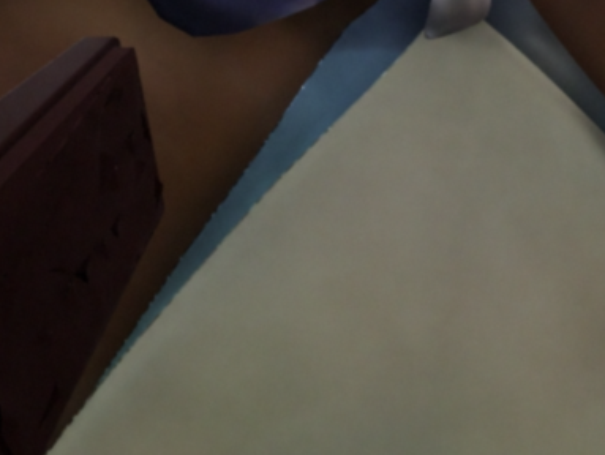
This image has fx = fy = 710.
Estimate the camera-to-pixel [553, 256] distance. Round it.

approximately 18 centimetres

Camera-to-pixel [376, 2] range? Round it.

approximately 16 centimetres

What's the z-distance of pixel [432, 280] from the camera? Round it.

approximately 17 centimetres

